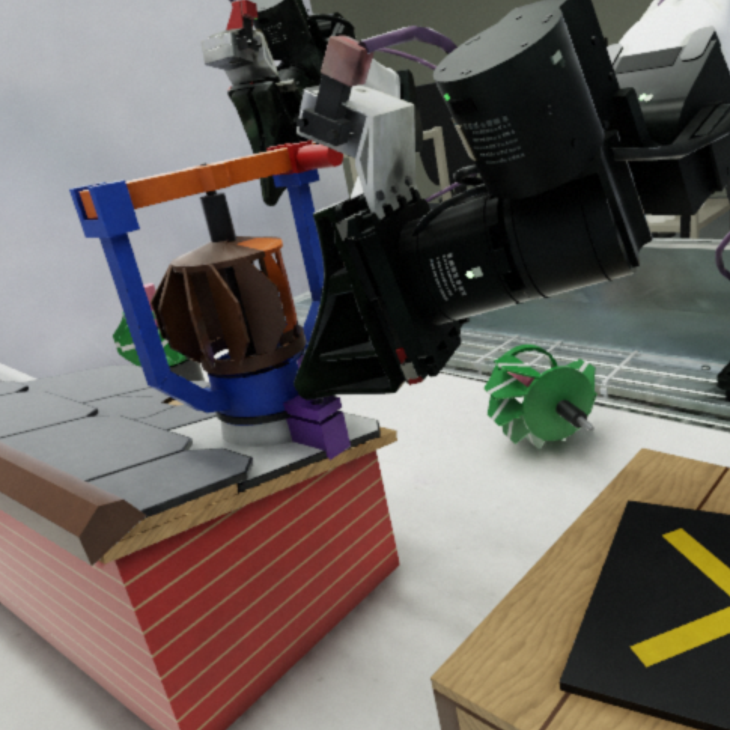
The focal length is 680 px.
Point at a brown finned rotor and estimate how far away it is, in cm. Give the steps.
Position in the image: (226, 300)
Edges: (150, 300), (285, 268)
Apparent size = sqrt((285 - 150)**2 + (300 - 268)**2) = 139 px
Real size ~ 8.4 cm
Distance = focal length * real size / apparent size = 680 * 8.4 / 139 = 41.1 cm
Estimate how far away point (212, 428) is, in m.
0.468
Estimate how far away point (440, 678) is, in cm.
27.1
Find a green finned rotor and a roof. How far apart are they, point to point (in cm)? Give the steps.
Green finned rotor: pixel (569, 396), depth ~ 57.9 cm
Roof: pixel (285, 520), depth ~ 40.4 cm
Gap in the image plane ~ 21.5 cm
Depth gap = 57.9 - 40.4 = 17.5 cm
Straight-line distance = sqrt(gap in the image plane**2 + depth gap**2) = sqrt(21.5**2 + 17.5**2) = 27.7 cm
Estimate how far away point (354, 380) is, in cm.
39.1
